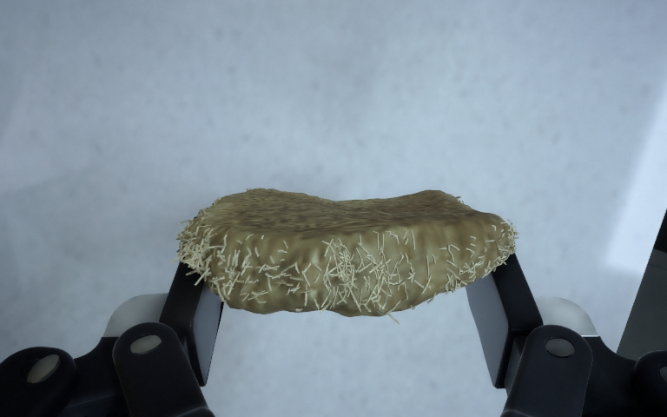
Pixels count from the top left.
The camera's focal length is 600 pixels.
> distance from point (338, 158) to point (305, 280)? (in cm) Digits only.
17.3
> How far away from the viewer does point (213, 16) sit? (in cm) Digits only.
27.1
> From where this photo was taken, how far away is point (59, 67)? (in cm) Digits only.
27.6
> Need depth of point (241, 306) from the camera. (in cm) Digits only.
11.7
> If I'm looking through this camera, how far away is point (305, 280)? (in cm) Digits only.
10.7
